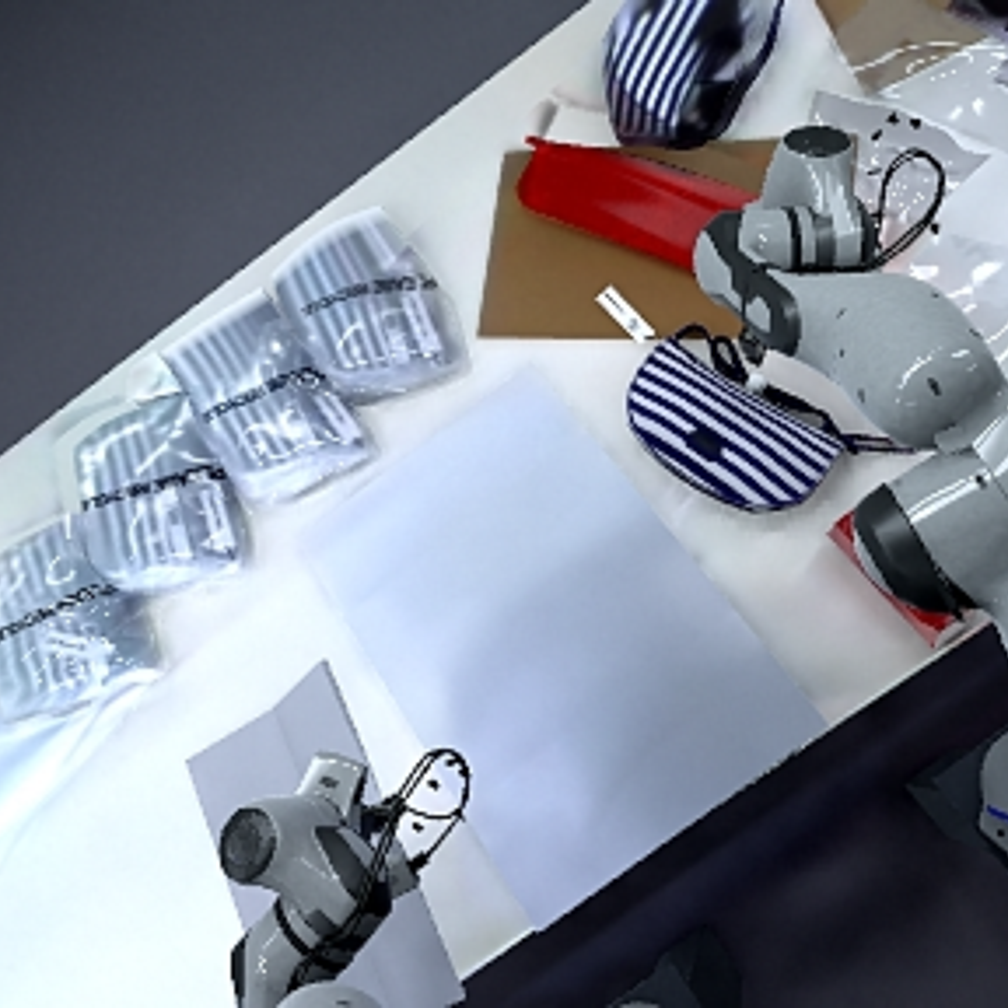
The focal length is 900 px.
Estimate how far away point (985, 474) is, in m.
0.654
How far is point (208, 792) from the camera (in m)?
1.387
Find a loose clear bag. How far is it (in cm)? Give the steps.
Position in the image: (915, 61)
Endpoints: (955, 129), (1000, 39)
Size in the image = sqrt((1000 - 955)**2 + (129 - 39)**2) = 101 px
Actual size ~ 14.2 cm
Distance = focal length * actual size / size in the image = 900 * 14.2 / 101 = 126.5 cm
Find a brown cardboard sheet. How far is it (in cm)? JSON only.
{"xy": [554, 271], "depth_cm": 145.6}
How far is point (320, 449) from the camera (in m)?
1.421
